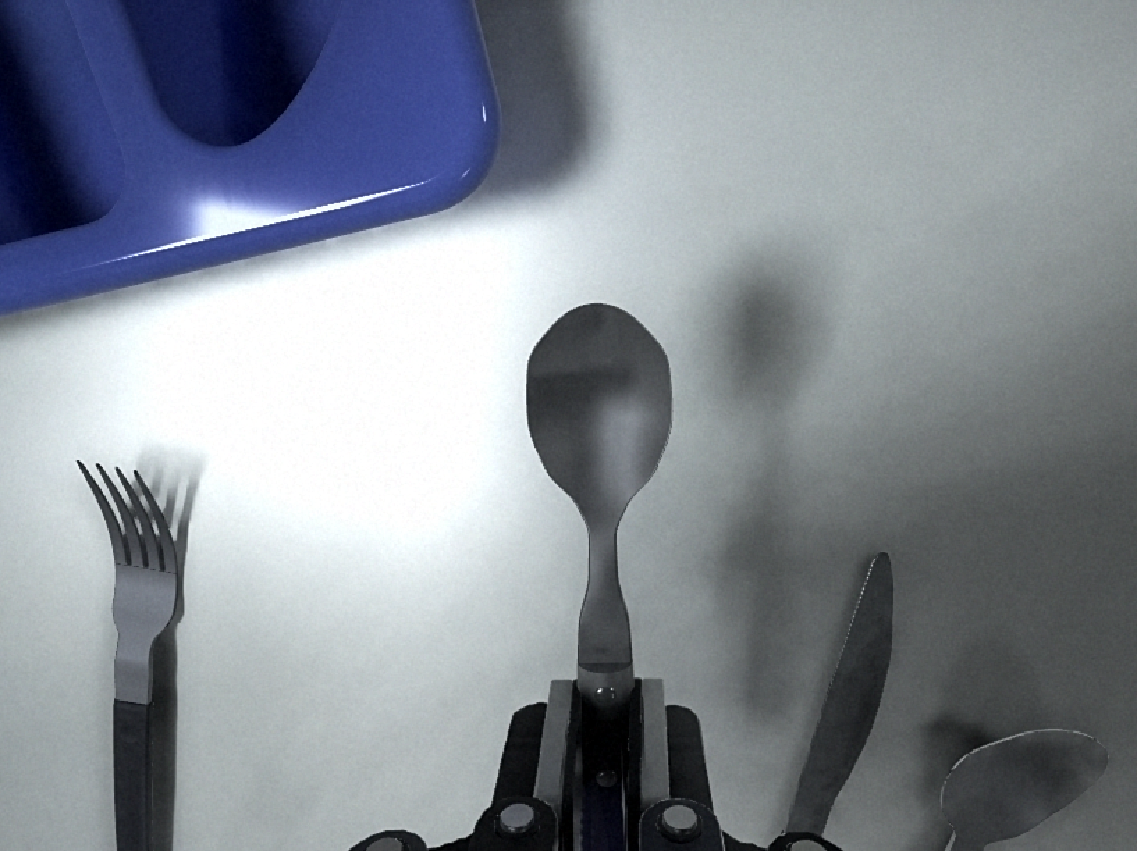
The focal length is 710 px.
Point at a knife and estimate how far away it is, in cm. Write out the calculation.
Location: (835, 746)
Opposite edges: (828, 691), (879, 707)
Apparent size = √((879 - 828)² + (707 - 691)²) = 53 px
Real size ≈ 1.8 cm
Distance = focal length × real size / apparent size = 710 × 1.8 / 53 = 24.1 cm
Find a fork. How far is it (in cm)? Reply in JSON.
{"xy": [139, 587], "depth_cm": 22.2}
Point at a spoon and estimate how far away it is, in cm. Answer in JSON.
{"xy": [1040, 783], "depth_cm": 23.5}
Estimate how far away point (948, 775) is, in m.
0.233
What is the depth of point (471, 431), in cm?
21.0
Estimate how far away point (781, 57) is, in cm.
18.4
